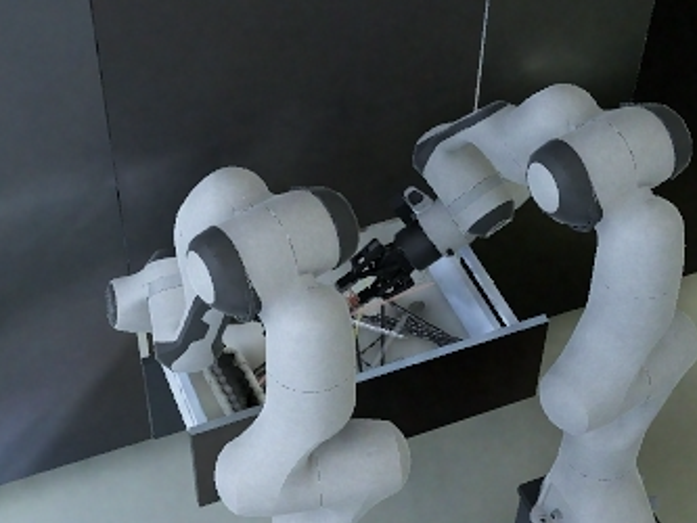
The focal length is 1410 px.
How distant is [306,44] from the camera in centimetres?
207.8

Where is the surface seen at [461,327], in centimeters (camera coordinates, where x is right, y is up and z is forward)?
(19.7, -11.5, 247.9)

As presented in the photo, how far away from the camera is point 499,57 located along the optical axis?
7.418 feet

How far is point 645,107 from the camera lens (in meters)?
1.817

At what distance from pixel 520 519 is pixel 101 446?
2.543 ft

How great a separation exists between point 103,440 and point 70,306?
1.250 ft

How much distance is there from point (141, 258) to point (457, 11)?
2.079 ft

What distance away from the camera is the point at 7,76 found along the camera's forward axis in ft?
6.234

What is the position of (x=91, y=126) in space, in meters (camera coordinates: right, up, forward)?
(-0.373, 0.196, 2.022)

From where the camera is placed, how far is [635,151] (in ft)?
5.800

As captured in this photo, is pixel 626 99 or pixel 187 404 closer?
pixel 187 404

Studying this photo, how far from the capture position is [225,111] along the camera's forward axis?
2.107m

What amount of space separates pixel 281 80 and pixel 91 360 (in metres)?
0.622

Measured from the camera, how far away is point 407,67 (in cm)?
219.5

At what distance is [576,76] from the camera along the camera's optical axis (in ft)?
7.765

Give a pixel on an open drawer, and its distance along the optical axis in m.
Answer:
(419, 377), 2.252 m

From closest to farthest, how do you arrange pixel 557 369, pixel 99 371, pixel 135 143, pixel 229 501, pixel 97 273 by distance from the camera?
pixel 229 501, pixel 557 369, pixel 135 143, pixel 97 273, pixel 99 371

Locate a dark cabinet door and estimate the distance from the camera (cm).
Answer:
(13, 116), 195.2 cm

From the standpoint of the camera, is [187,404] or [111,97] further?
[187,404]
